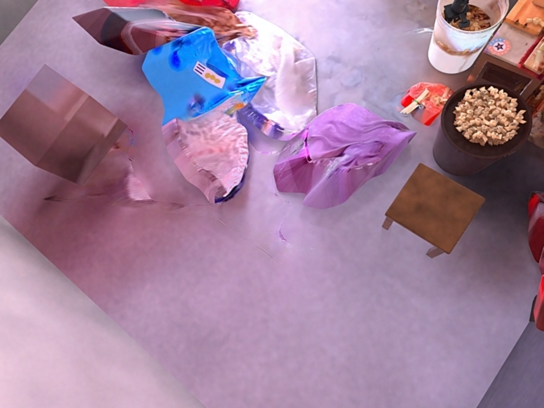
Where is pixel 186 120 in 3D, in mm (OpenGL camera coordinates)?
(-478, 470, -2093)

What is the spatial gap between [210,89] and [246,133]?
310mm

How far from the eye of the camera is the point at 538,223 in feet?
5.417

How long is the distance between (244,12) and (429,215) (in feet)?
5.510

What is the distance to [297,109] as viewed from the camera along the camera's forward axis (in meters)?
2.067

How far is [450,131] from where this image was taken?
163.1cm

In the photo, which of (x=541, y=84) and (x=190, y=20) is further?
(x=190, y=20)

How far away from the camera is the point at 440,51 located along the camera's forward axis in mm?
1897

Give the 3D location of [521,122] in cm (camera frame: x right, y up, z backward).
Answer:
(102.1, 33.3, -152.6)

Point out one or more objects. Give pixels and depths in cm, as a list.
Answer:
- red plastic bag [435, 105]: 192.3 cm
- purple bag [344, 162]: 179.6 cm
- blue sack [195, 62]: 202.0 cm

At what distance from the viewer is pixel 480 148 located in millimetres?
1590

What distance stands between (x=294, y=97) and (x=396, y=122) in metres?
0.576

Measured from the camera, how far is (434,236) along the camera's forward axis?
5.037 ft

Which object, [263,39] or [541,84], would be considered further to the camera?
[263,39]

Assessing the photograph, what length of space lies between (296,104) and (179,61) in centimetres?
67.1

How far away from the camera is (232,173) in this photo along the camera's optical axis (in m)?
2.003

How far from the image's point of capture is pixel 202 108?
6.689 feet
